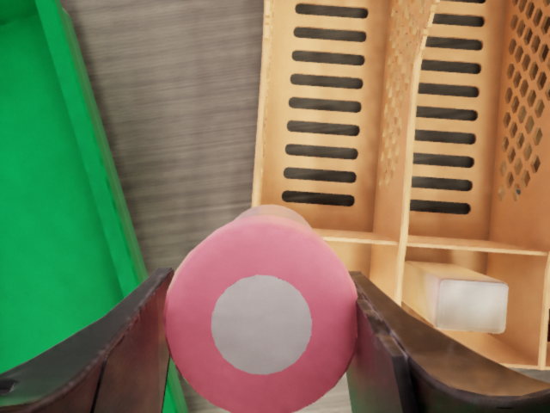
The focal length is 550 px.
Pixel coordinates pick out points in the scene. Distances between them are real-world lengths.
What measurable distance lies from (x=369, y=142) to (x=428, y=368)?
0.303 metres

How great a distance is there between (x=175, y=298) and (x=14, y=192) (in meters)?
0.306

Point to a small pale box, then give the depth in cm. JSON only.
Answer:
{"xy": [459, 299], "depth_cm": 28.9}

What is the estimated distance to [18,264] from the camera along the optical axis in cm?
38.0

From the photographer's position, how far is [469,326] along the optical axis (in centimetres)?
28.9

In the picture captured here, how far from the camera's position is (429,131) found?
1.252 ft

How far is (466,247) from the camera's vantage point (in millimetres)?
294

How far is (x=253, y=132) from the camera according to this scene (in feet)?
1.251

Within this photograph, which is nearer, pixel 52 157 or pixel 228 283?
pixel 228 283

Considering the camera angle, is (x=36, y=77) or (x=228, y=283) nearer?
(x=228, y=283)

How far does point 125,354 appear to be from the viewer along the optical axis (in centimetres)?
10.1

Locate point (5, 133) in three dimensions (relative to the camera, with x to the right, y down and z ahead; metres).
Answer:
(-0.186, -0.050, 0.379)

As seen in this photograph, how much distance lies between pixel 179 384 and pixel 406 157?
0.217 metres

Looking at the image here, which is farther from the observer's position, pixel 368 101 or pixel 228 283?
pixel 368 101

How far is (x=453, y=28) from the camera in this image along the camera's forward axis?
0.373 meters

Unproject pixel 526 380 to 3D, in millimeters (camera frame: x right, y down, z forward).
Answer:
(34, 23, 74)

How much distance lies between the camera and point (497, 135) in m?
0.373
